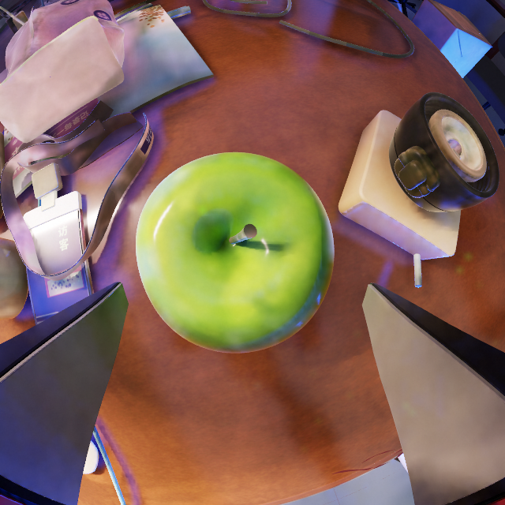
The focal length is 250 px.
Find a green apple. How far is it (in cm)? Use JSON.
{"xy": [233, 273], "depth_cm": 7.6}
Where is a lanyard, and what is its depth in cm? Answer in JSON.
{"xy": [92, 134], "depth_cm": 14.0}
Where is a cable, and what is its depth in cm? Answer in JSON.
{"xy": [109, 465], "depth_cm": 11.4}
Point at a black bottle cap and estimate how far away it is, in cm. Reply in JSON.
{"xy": [437, 177], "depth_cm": 8.4}
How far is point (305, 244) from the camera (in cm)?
7.6
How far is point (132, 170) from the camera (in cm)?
14.3
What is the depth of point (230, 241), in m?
0.083
